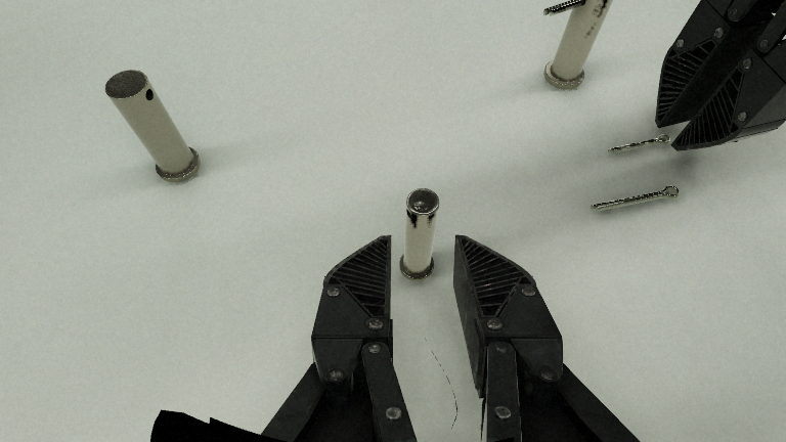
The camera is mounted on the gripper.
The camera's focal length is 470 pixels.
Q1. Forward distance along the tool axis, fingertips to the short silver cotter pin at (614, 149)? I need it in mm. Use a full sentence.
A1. Projected onto the approach axis, the distance from the fingertips to the short silver cotter pin at (614, 149) comes to 88 millimeters.

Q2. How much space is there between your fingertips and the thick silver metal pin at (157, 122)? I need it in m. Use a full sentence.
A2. The distance from the fingertips to the thick silver metal pin at (157, 122) is 0.151 meters.

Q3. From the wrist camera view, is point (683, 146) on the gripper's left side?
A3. No.

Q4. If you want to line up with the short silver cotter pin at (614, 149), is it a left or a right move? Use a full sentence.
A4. To bring the tool in line with the short silver cotter pin at (614, 149), nudge it right.

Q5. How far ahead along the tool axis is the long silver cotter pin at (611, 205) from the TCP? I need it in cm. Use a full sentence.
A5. For the fingertips to be even with the long silver cotter pin at (611, 205), the arm must advance 5.5 centimeters.

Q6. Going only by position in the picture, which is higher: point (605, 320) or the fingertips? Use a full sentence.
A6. The fingertips are higher in the picture.

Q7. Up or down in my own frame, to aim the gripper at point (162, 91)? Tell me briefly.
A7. It's up.

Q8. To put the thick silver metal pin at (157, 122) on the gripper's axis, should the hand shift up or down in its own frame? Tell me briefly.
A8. Move the gripper up.

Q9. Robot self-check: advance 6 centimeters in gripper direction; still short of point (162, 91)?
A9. Yes.

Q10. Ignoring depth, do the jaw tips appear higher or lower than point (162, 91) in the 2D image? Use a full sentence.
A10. The jaw tips are lower in the 2D image.

